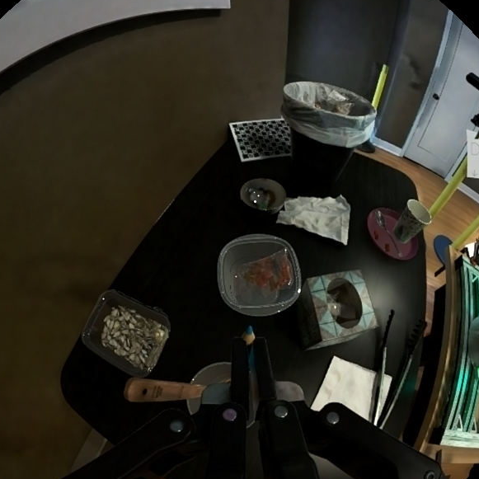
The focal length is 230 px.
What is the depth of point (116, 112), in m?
0.35
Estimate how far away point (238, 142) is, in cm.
76.4
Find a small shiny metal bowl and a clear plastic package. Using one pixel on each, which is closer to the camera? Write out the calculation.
Small shiny metal bowl: pixel (259, 195), depth ≈ 63.8 cm
Clear plastic package: pixel (273, 271), depth ≈ 44.0 cm
Depths: 44.0 < 63.8
Closer to the camera: clear plastic package
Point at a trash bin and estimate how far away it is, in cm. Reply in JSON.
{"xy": [316, 157], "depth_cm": 57.0}
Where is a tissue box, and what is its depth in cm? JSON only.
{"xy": [314, 291], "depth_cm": 35.4}
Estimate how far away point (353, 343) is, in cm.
41.9
